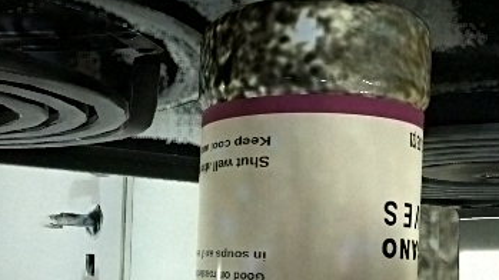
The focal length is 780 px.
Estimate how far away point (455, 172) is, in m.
0.315
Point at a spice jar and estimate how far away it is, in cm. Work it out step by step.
Position in the image: (290, 266)
Edges: (197, 223), (418, 229)
Apparent span = √((418 − 197)² + (229 − 223)²) = 221 px
Real span ≈ 4.1 cm
Distance = focal length × real span ÷ apparent span = 780 × 4.1 ÷ 221 = 14.5 cm
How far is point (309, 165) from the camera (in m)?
0.137
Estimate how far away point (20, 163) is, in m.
0.377
